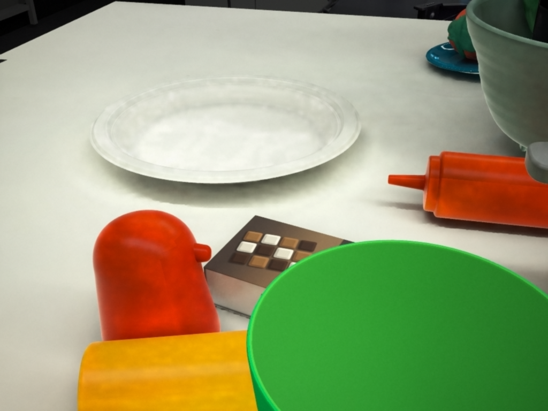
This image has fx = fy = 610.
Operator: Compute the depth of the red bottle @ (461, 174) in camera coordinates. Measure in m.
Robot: 0.308 meters
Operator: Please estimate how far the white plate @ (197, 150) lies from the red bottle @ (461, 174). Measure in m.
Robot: 0.173 meters
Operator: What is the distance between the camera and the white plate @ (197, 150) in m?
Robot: 0.400 meters
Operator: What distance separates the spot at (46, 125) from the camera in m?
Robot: 0.443 meters
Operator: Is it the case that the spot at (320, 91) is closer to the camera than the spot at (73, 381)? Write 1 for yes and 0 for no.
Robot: 0
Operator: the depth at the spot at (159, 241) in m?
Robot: 0.210 meters
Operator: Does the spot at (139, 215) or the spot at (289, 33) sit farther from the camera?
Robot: The spot at (289, 33)
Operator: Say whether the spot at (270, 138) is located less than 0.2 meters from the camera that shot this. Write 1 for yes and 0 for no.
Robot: 0
